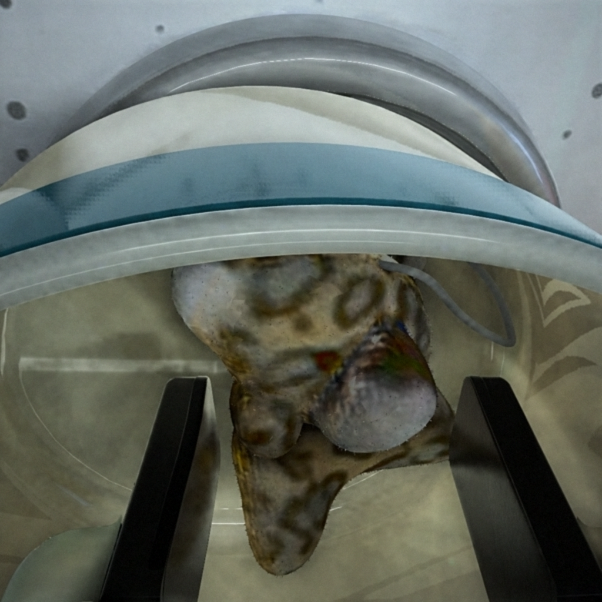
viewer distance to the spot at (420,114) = 10 cm
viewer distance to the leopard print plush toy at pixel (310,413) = 8 cm
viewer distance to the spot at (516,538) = 7 cm
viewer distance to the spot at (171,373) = 11 cm
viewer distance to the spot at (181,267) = 7 cm
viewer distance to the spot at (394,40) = 9 cm
